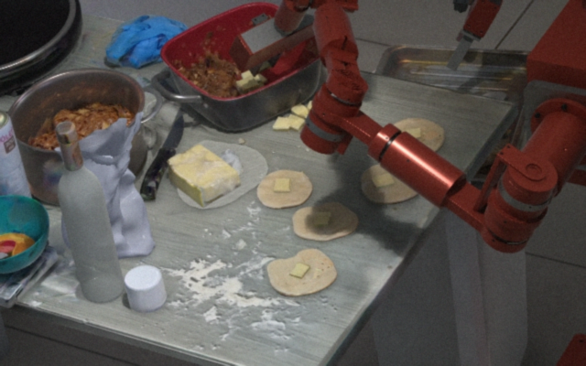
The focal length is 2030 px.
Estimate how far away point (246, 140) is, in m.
3.505
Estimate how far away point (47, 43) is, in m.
3.710
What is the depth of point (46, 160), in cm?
335.7
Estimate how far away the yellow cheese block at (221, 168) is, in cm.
362.7
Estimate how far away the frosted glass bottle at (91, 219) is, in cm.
321.0
